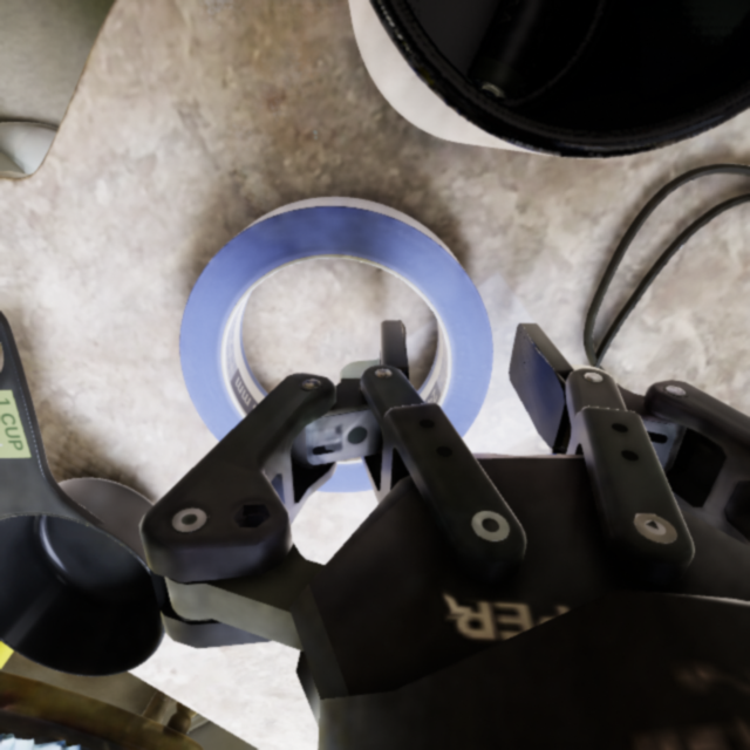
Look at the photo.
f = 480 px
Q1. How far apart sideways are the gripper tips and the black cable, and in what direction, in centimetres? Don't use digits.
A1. Nine centimetres right.

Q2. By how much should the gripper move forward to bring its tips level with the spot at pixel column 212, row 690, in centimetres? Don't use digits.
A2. One centimetre.

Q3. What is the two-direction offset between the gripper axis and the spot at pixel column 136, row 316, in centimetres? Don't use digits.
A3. Twelve centimetres left, zero centimetres up.

